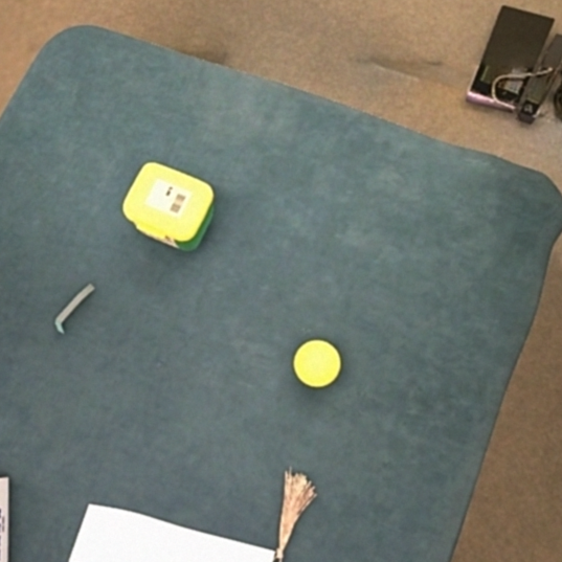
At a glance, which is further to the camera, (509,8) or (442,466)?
(509,8)

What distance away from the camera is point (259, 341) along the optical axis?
730mm

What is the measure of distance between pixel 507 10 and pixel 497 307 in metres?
1.22

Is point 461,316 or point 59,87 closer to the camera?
point 461,316

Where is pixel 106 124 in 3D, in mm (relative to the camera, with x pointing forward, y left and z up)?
(814, 226, 203)

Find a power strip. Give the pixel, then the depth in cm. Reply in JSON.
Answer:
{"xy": [558, 43], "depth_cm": 164.7}

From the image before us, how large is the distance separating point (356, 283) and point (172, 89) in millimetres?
352

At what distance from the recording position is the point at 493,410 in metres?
0.70

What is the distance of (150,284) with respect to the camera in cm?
75.2

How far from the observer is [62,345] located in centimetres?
73.1

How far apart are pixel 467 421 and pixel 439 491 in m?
0.08

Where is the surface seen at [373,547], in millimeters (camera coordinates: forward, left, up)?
(664, -98, -284)

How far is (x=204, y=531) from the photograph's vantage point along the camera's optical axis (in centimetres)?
67.1

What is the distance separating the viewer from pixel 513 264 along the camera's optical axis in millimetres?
753

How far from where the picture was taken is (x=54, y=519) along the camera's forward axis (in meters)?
0.68

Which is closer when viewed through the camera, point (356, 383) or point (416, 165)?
point (356, 383)

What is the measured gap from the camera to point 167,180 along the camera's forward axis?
0.71 meters

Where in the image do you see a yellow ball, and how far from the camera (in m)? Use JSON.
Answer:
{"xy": [323, 369], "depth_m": 0.672}

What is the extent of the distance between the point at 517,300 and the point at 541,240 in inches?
3.25

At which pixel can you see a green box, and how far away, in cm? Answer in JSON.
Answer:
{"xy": [159, 190], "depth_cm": 71.1}
